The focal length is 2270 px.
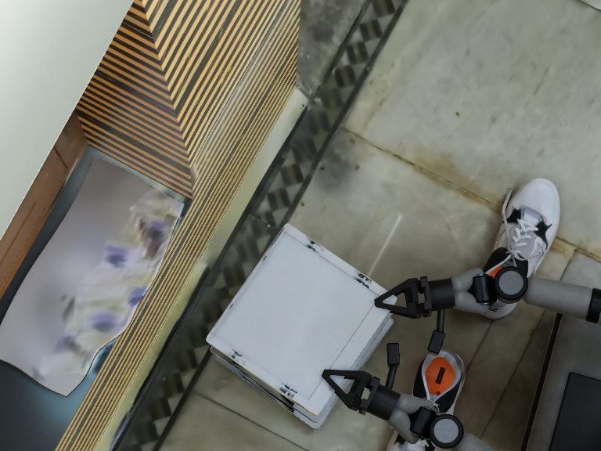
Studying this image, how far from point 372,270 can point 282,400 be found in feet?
1.23

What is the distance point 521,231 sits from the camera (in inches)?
176.67

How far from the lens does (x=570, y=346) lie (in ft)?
14.22

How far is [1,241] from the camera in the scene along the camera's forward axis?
3.63 metres

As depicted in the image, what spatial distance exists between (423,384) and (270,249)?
44.5 cm

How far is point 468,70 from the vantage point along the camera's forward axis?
462.3 cm

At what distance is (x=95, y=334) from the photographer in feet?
12.55

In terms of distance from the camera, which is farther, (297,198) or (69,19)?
(297,198)

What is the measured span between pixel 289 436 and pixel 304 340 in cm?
37.7

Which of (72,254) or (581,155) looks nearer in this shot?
(72,254)

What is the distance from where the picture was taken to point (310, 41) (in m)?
4.64

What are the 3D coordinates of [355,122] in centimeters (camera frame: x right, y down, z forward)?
(11.2, -20.9, 460.7)

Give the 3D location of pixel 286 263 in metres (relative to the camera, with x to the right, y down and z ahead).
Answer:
(-0.027, 0.070, 4.208)

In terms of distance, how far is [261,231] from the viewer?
457.1cm

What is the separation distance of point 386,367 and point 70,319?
89.8 centimetres

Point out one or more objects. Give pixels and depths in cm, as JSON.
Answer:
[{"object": "white rectangular stand", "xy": [273, 318], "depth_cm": 419.1}, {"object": "floral cloth", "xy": [104, 267], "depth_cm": 384.0}]

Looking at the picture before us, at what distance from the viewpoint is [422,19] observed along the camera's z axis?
4.64 meters

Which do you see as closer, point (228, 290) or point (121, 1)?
point (121, 1)
